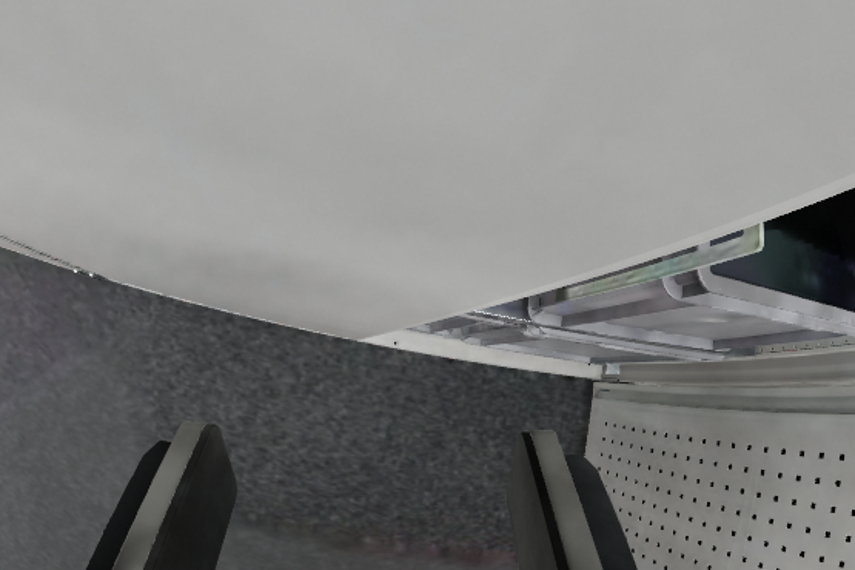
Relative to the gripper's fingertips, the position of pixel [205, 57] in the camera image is higher.
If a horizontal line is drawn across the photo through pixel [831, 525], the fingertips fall above it.
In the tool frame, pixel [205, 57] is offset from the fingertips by 2.3 centimetres to the left, 7.2 centimetres up and 0.6 centimetres forward.
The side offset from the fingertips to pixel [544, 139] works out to 2.9 centimetres to the right.
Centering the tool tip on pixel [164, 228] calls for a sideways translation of 10.7 centimetres to the left.
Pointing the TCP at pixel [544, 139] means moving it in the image up.
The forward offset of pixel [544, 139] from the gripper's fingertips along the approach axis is 0.7 centimetres.
